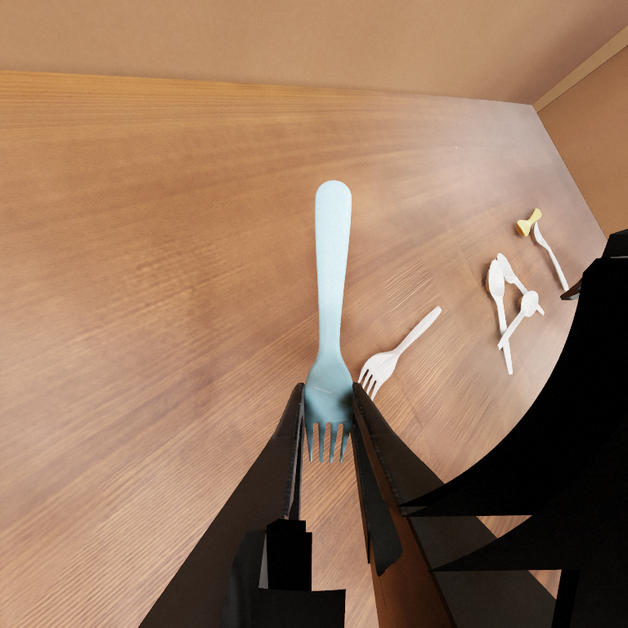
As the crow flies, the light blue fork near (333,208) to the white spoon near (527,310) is 38.1 centimetres.
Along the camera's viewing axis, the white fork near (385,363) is 19.7 centimetres out.
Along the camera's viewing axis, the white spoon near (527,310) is 31.6 centimetres out.
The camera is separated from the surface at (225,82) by 20.3 centimetres.
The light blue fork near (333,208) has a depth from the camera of 11.6 centimetres.
